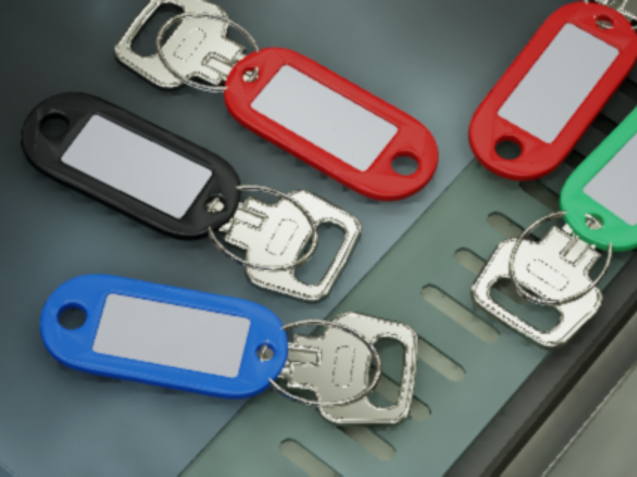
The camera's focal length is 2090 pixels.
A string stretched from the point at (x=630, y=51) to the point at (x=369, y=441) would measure 10.6 cm.
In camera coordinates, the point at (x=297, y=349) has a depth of 41.2 cm.
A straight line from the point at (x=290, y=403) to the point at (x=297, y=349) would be 1.1 cm long.
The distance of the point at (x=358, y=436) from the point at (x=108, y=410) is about 4.9 cm.
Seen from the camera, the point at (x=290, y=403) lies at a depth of 40.9 cm.
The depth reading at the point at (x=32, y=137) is 43.5 cm.
